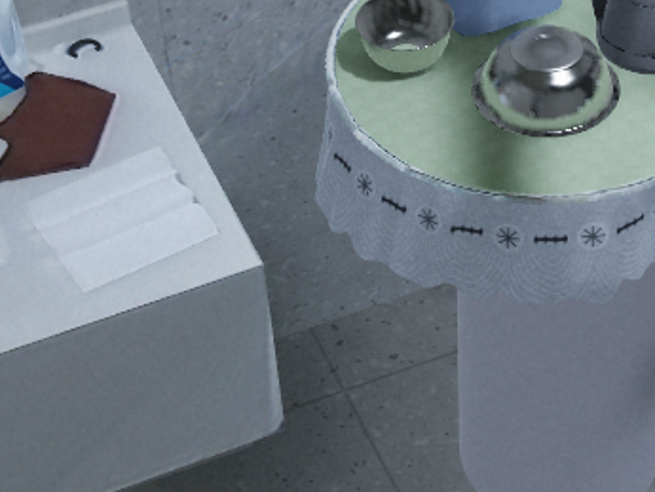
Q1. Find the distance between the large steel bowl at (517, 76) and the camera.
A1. 236cm

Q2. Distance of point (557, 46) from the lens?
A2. 239cm

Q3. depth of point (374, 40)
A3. 252cm

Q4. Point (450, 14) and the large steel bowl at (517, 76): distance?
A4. 17cm

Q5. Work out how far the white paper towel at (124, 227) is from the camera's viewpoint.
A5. 240cm

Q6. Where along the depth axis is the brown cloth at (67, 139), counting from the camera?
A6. 253cm

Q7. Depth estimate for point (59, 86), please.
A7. 263cm

